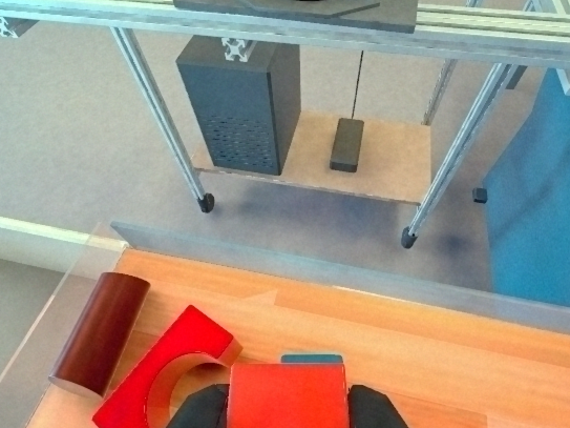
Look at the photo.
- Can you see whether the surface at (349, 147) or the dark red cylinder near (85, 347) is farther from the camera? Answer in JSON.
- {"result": "surface at (349, 147)"}
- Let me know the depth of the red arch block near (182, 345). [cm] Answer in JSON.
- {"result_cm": 15.5}
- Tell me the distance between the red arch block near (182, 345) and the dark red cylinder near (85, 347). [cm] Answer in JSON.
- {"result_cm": 4.8}
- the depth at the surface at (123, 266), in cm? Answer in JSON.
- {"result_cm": 21.3}
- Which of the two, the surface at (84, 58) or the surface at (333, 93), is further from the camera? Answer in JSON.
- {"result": "surface at (84, 58)"}
